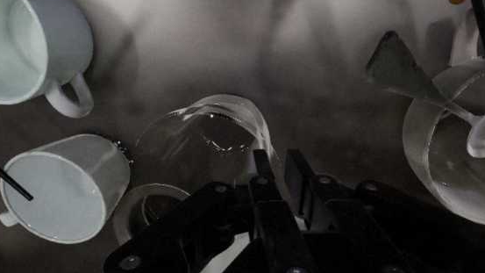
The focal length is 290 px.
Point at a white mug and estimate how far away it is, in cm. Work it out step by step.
Position in the image: (82, 196)
Endpoints: (48, 144), (85, 240)
Apparent span = √((85 - 48)² + (240 - 144)²) = 103 px
Physical span ≈ 8.9 cm
Depth = focal length · physical span / apparent span = 290 · 8.9 / 103 = 25.1 cm
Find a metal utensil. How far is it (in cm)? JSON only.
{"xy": [403, 73], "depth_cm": 13.0}
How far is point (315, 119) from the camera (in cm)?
26.2
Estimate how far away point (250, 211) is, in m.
0.122
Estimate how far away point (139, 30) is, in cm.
24.7
